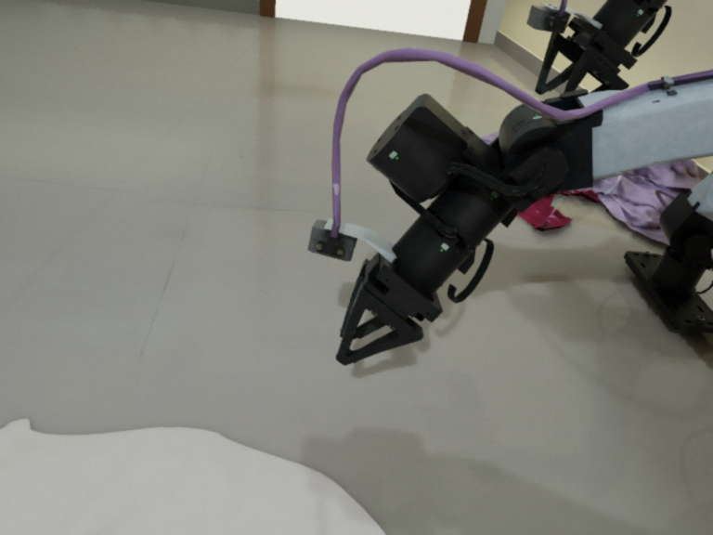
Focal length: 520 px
whats closer to the camera the spot at (635,19) or the spot at (389,342)
Tell me briefly.

Going with the spot at (389,342).

whats closer to the camera the spot at (374,343) or the spot at (594,136)
Tell me briefly.

Going with the spot at (594,136).

whats closer to the camera the spot at (23,430) or the spot at (81,528)
Tell me briefly.

Going with the spot at (81,528).

